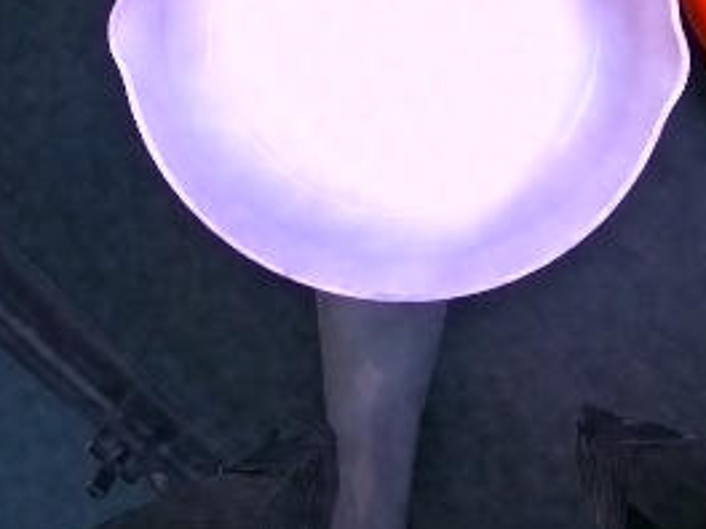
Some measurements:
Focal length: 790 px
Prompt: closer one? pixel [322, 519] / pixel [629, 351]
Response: pixel [322, 519]

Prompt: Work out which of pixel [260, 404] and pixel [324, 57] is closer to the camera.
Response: pixel [324, 57]

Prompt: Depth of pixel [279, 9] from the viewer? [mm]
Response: 183

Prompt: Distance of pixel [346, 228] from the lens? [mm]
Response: 194

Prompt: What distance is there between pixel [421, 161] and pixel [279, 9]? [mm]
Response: 51

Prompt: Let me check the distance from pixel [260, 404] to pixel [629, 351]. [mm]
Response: 103

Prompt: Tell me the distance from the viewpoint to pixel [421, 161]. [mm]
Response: 192

